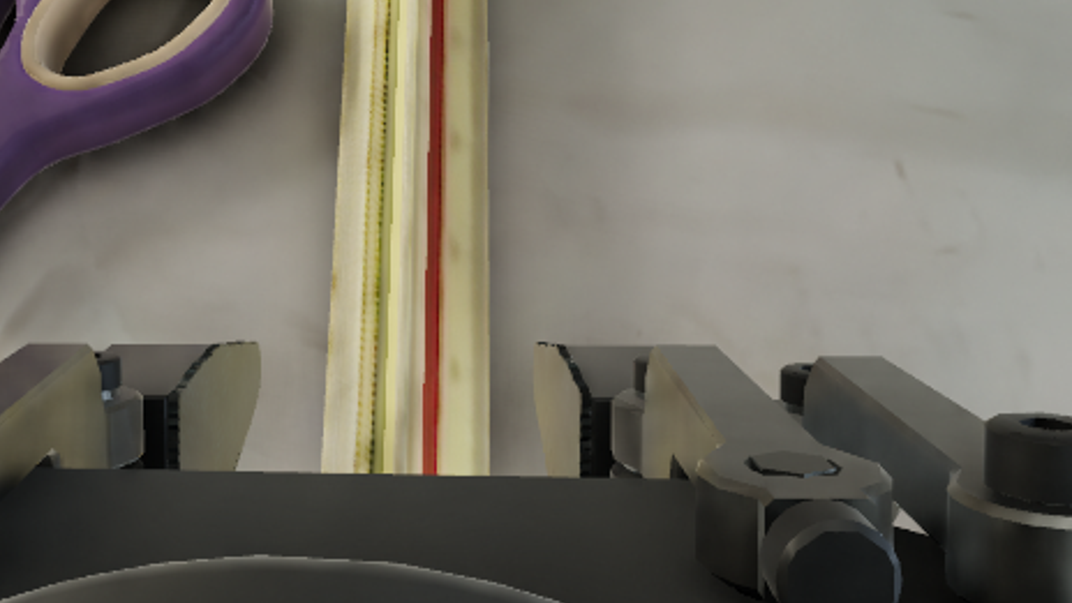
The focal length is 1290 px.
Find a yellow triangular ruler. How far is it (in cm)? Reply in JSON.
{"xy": [417, 216], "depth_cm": 19.6}
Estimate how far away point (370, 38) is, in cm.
22.7
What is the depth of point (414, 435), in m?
0.183
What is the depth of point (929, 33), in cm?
23.5
